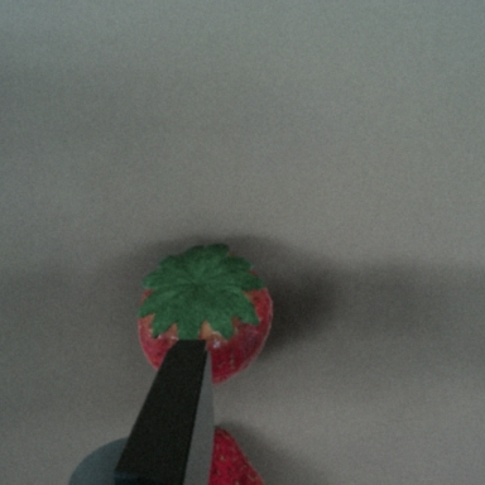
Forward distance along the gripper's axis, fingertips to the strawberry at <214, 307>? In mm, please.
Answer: around 19 millimeters
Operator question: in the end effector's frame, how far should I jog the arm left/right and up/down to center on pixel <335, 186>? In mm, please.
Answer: 3 millimeters left, 22 millimeters up
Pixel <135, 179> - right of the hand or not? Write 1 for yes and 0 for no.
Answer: 0
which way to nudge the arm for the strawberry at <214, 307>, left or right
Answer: left
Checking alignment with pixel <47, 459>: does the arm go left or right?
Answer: left
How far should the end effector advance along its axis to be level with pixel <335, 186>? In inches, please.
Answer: around 1.9 inches
